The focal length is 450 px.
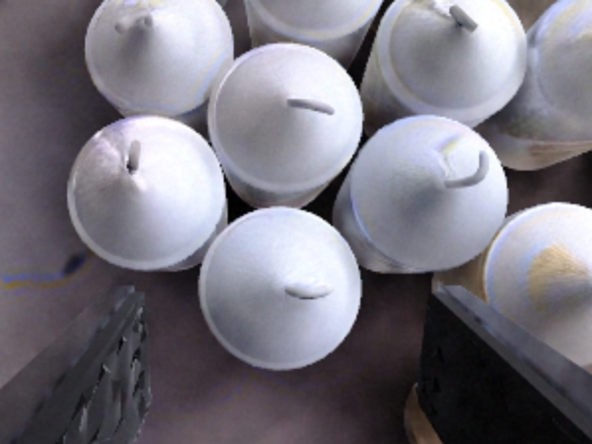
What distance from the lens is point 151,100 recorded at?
0.111 m

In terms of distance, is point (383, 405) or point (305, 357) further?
point (383, 405)

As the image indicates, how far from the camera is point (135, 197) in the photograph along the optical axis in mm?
94

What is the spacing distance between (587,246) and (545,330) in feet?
0.068

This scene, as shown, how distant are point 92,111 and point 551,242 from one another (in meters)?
0.137

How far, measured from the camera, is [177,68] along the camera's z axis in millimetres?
111

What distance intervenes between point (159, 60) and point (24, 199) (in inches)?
2.75

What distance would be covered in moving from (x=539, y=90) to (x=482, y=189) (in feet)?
0.096

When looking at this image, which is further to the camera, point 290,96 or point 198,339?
point 198,339

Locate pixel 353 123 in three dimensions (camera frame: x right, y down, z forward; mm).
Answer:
(13, -23, 111)

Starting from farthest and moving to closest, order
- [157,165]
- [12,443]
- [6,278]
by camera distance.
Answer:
[6,278]
[157,165]
[12,443]

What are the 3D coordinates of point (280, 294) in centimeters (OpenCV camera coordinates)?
(-0.4, 1.6, 9.4)

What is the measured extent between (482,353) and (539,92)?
3.21 inches

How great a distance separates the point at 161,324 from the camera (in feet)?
0.446

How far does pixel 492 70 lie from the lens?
11.3cm

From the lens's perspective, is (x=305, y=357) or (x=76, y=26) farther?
(x=76, y=26)

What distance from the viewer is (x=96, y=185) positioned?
0.322 feet

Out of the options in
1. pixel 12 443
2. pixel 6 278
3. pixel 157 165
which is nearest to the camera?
pixel 12 443

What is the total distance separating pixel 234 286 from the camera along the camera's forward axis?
0.323 feet

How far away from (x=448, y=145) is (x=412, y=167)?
12 mm

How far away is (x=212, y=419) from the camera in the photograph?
0.133 meters

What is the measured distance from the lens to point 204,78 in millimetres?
113

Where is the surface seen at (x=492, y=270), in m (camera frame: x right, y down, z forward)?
(0.044, 0.012, 0.107)
